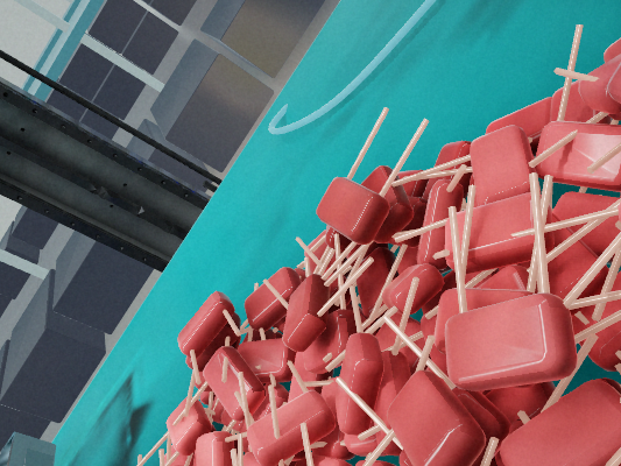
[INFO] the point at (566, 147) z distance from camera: 10.2 cm
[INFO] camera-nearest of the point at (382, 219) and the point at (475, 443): The point at (475, 443)
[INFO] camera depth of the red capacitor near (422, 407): 8.6 cm
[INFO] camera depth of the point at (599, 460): 7.2 cm
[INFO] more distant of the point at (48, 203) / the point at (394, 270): The point at (48, 203)
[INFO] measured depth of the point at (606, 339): 8.6 cm
